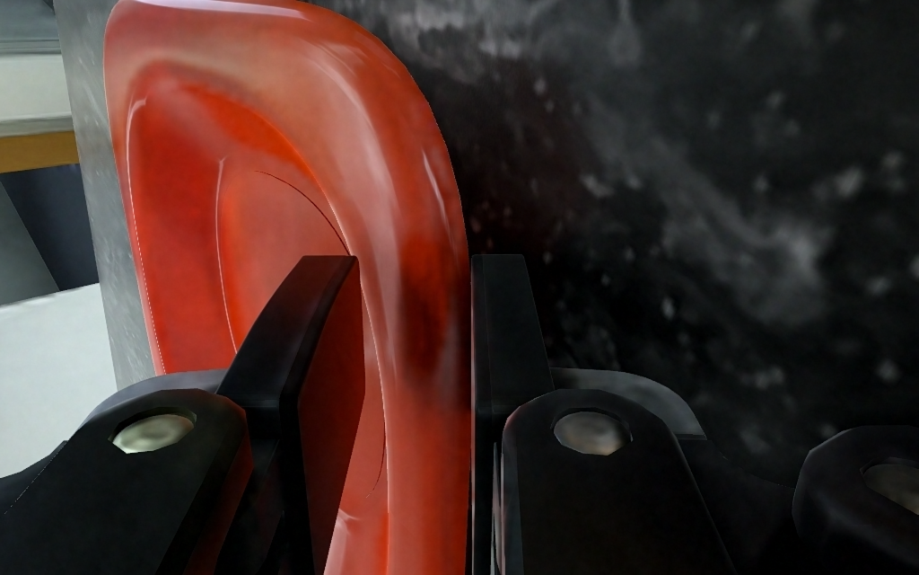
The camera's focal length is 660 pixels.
Would the hand remain short of pixel <476, 65> following a 30mm forward move along its axis?

No.

Would the hand remain short of pixel <382, 451> following a 50mm forward move along its axis?

No.

Would the hand remain short of pixel <364, 530> following a 20mm forward move along its axis?

Yes.

